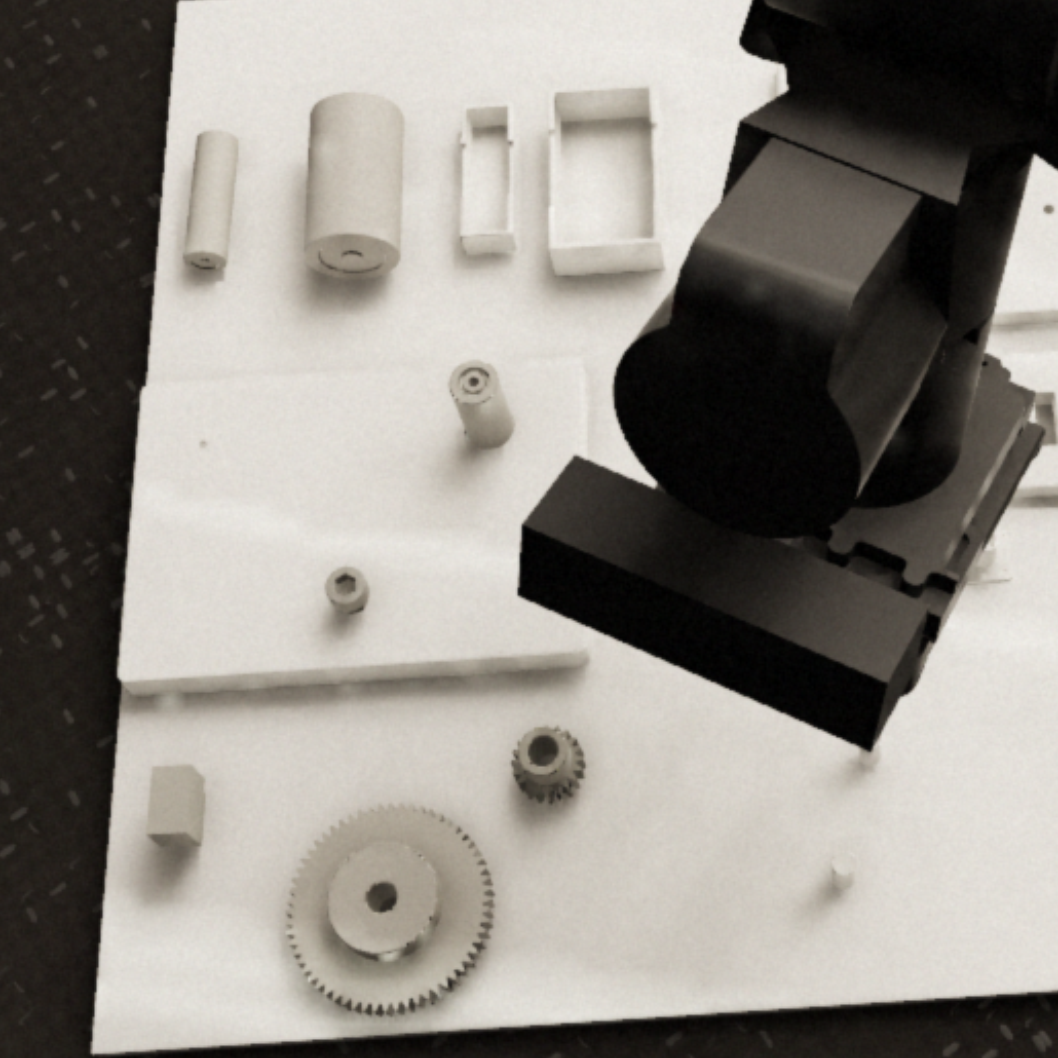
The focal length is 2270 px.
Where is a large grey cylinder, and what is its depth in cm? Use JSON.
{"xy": [368, 161], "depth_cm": 78.9}
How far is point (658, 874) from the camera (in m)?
0.705
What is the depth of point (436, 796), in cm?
71.8
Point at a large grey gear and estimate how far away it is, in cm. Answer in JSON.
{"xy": [333, 960], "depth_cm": 68.5}
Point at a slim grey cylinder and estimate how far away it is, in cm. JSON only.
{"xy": [202, 237], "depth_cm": 79.5}
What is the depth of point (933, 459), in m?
0.566
